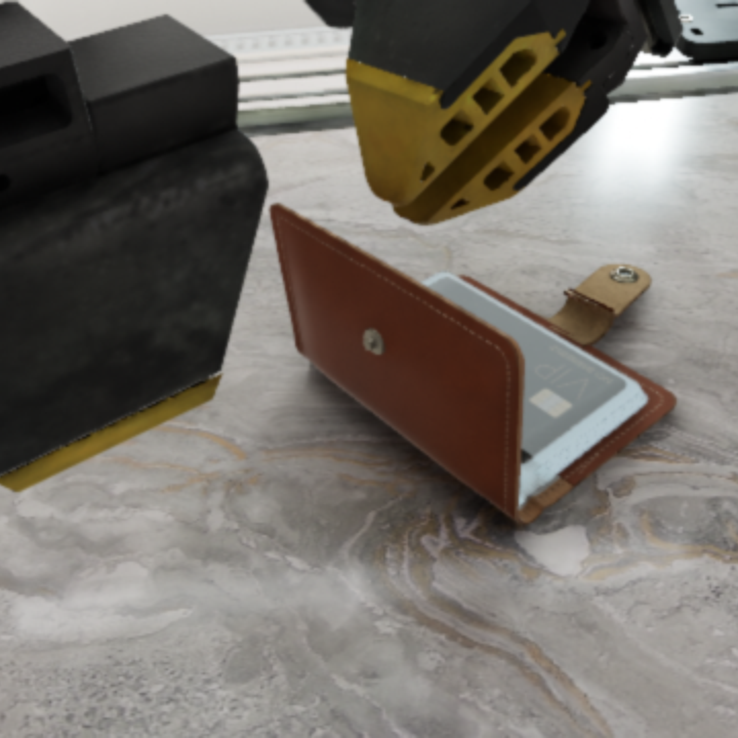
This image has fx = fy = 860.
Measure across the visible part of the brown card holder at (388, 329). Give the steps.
Real size ~ 13.0 cm
Opposite edges: (295, 346), (670, 412)
Apparent size = sqrt((670 - 295)**2 + (412 - 346)**2) = 381 px
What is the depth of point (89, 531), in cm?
26.8
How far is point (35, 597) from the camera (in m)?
0.250
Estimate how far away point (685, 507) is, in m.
0.263
